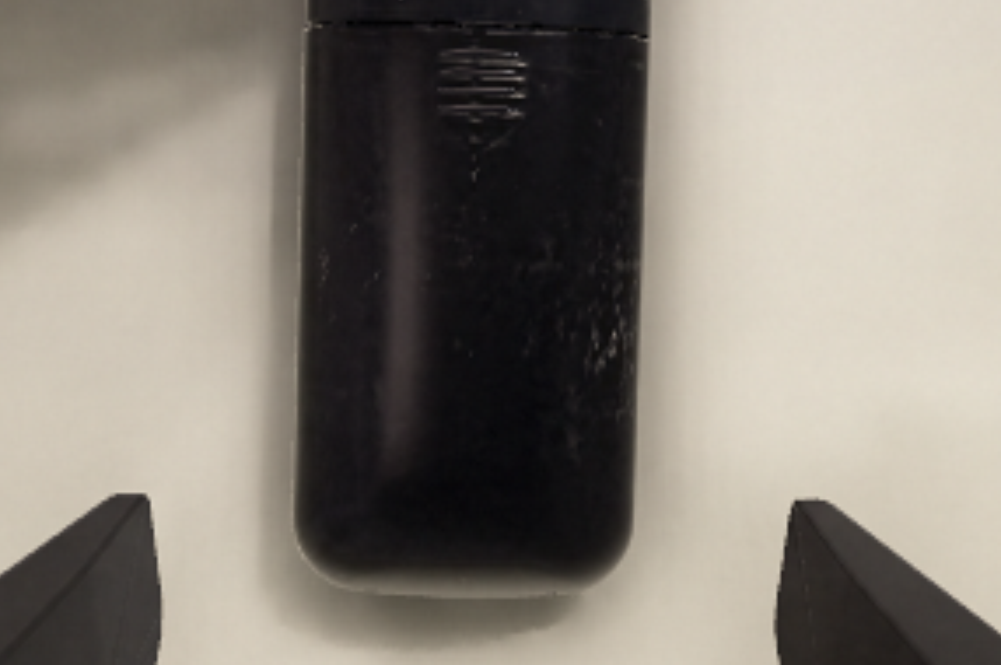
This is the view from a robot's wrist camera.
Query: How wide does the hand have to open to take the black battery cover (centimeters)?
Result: 3.6 centimetres.
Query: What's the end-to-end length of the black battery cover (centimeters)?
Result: 6.1 centimetres.
